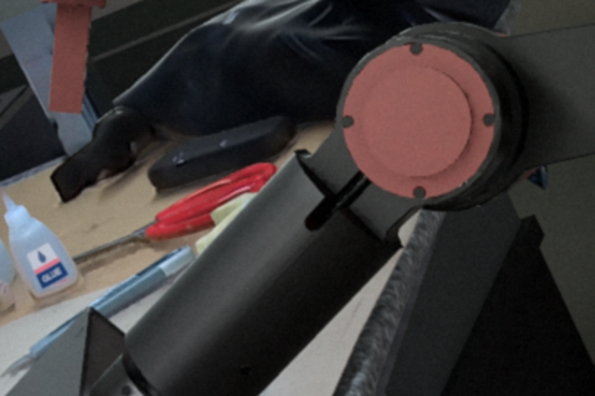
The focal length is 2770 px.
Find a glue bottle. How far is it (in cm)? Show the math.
Position in the image: (37, 253)
Edges: (22, 226), (63, 299)
Span in pixels = √((63 − 22)² + (299 − 226)²) = 84 px
Actual span ≈ 5.6 cm
Distance = focal length × actual span ÷ span in pixels = 2770 × 5.6 ÷ 84 = 184.7 cm
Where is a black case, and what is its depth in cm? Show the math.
Position in the image: (249, 141)
Edges: (146, 174), (298, 128)
Span in pixels = √((298 − 146)² + (174 − 128)²) = 159 px
Actual span ≈ 11.7 cm
Distance = focal length × actual span ÷ span in pixels = 2770 × 11.7 ÷ 159 = 203.8 cm
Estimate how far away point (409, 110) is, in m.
0.83
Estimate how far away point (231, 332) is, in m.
0.84
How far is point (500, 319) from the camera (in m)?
2.65
